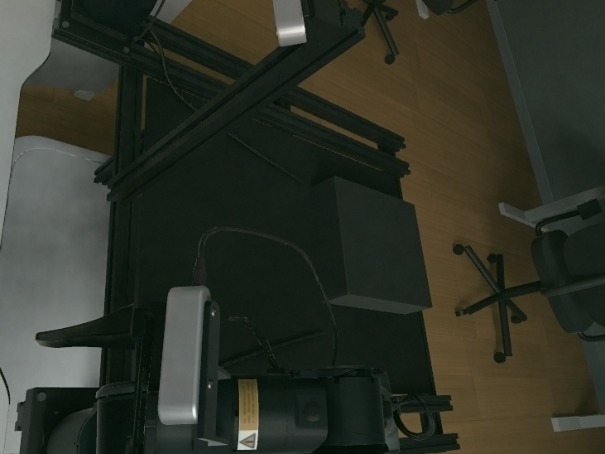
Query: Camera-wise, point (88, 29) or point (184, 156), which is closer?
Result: Point (184, 156).
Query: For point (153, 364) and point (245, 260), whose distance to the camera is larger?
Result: Point (245, 260).
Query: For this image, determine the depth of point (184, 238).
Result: 33.0 inches.
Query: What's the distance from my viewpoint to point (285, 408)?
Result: 15.6 inches.
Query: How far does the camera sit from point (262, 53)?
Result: 93.5 inches.
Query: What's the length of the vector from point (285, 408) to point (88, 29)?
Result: 25.7 inches.
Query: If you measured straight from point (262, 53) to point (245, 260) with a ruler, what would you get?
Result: 66.1 inches.
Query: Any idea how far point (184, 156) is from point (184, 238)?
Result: 8.0 inches.
